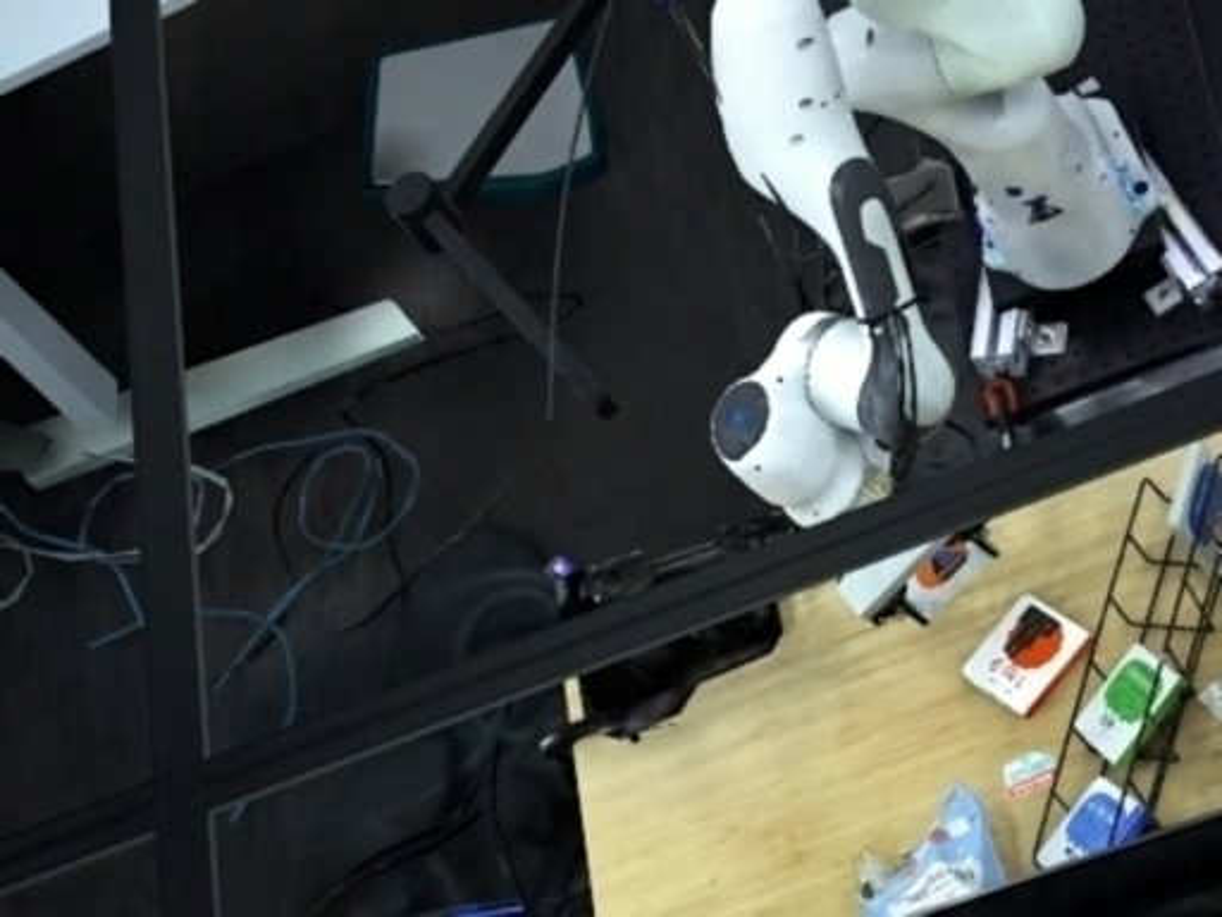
the white book at [1025, 643] depth value: 3.97 m
the white book at [1025, 643] real width: 0.10 m
